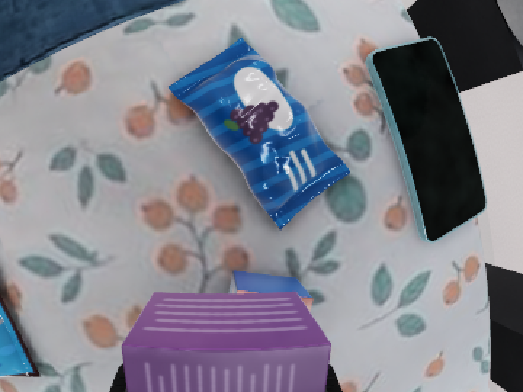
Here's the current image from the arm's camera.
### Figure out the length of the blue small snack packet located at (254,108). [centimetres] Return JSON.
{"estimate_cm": 12}

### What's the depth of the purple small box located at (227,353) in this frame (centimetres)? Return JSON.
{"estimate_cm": 8}

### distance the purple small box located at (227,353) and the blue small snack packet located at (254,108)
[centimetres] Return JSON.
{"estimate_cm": 14}

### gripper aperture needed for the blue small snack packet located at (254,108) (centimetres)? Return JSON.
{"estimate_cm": 5}

